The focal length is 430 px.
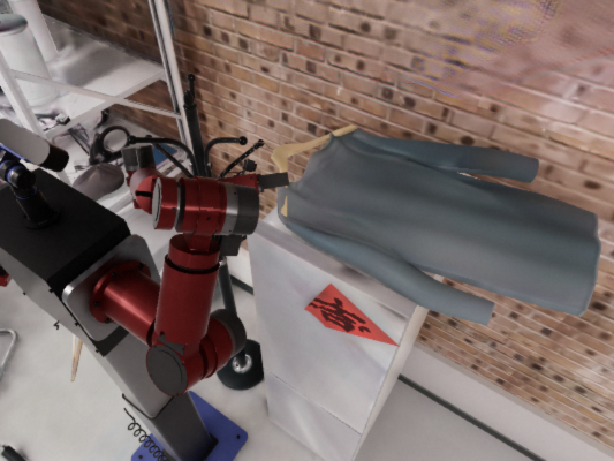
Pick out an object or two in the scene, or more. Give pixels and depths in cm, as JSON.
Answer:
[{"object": "black coat rack", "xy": [192, 120], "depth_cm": 110.1}, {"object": "red paper decoration", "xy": [334, 309], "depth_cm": 107.5}, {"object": "hanging blue-grey garment", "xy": [389, 225], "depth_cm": 107.2}]

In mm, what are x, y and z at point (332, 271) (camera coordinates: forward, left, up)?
(1001, -59, -95)

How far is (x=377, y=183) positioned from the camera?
46.97 inches

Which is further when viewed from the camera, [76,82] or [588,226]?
[76,82]

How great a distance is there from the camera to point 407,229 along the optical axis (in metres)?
1.06

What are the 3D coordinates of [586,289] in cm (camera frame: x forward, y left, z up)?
(93.5, -60.8, -12.9)

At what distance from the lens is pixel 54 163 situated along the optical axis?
0.75m

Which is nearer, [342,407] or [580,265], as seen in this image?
[580,265]

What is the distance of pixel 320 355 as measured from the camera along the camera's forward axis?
1.32 m

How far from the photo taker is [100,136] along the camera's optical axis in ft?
6.18

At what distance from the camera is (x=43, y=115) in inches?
58.39

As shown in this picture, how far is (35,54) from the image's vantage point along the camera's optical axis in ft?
4.70

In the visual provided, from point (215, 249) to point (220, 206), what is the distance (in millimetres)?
80

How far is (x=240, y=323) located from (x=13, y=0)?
1.54 m

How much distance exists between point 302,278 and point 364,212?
233 mm

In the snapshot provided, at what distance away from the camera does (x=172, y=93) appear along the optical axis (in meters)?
1.78

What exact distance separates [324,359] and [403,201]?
546mm

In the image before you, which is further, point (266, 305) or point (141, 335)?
point (266, 305)
